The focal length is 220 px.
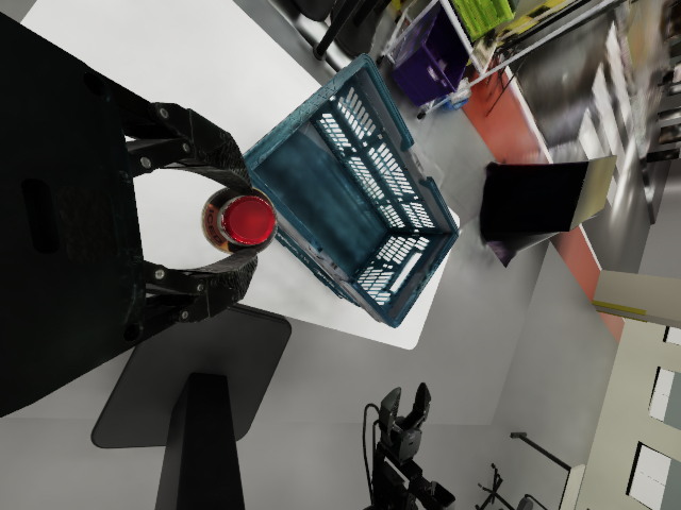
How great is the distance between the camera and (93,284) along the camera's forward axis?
0.192 ft

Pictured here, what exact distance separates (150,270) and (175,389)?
3.746 ft

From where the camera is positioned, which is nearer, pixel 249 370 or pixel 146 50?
pixel 146 50

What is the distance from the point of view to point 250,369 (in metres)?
1.052

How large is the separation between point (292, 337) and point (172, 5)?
4.795 ft

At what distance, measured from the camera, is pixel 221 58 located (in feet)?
1.559

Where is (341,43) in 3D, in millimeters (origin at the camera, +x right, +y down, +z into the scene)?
(3, -1324, 1402)

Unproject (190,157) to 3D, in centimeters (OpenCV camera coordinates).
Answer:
(-7.5, -4.9, 11.3)

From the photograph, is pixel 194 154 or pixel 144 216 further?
pixel 144 216

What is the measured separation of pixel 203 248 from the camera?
50.2cm

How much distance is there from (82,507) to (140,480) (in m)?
0.207

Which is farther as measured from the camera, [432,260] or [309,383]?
[309,383]

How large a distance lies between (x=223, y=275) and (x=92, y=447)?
1.643 metres

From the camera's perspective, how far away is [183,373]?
2.998 ft

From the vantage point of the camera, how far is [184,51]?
44.3 cm

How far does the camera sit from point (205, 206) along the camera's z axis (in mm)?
188

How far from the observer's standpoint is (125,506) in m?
1.120
